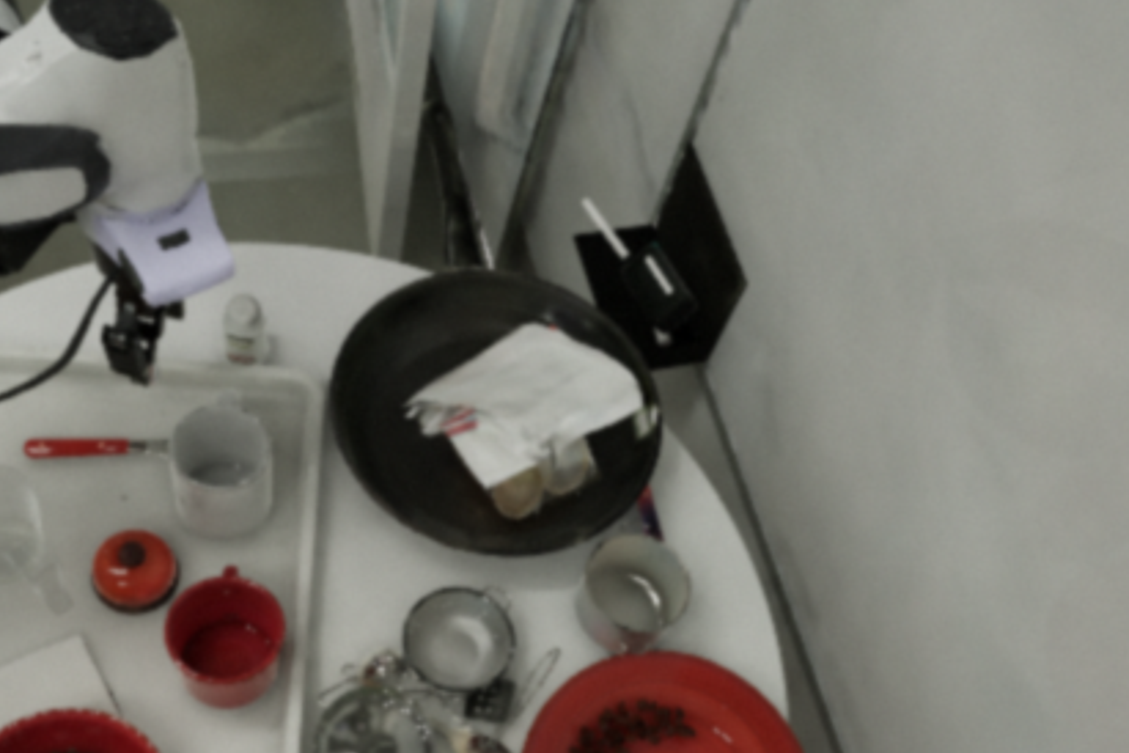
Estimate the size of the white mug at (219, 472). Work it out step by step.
Physical size ≈ 12.9 cm
Opposite edges: (219, 390), (219, 540)
Size in the image = 540 − 390 = 150 px
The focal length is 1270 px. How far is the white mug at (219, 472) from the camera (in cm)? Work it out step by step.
Distance = focal length × physical size / size in the image = 1270 × 12.9 / 150 = 109.2 cm
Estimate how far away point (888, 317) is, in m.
1.12
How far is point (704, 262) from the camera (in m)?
1.46
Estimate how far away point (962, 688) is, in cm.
109.5
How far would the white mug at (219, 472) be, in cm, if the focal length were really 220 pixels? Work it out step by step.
Distance = focal length × physical size / size in the image = 220 × 12.9 / 150 = 18.9 cm
